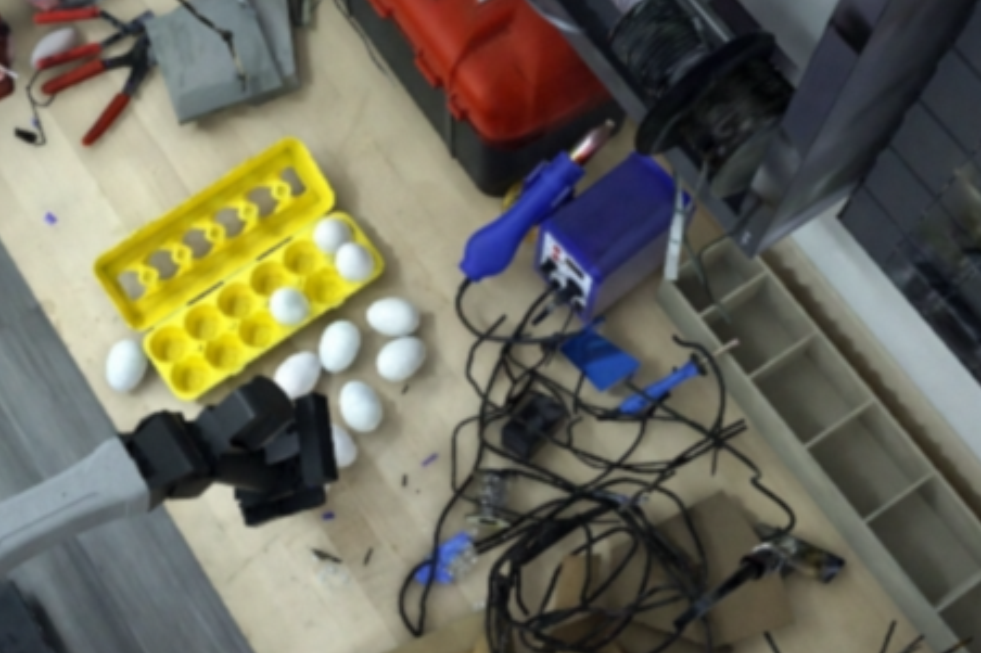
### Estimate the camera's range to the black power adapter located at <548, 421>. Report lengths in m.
1.47 m or so.

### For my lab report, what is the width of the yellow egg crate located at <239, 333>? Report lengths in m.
It's about 0.28 m across.

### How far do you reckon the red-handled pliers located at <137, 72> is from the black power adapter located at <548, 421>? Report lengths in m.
They're about 0.70 m apart.

